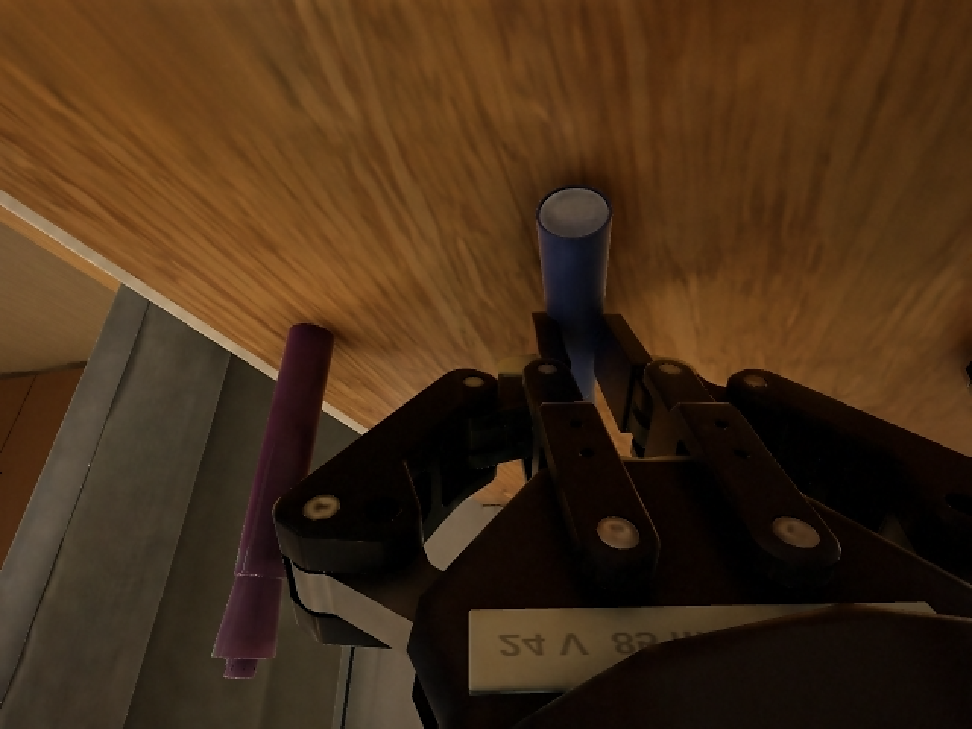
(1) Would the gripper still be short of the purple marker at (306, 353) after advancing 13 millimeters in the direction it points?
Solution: yes
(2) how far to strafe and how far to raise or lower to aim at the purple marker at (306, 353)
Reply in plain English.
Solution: For a straight-on approach to the purple marker at (306, 353), shift the end effector 96 millimeters to the left and 15 millimeters down.
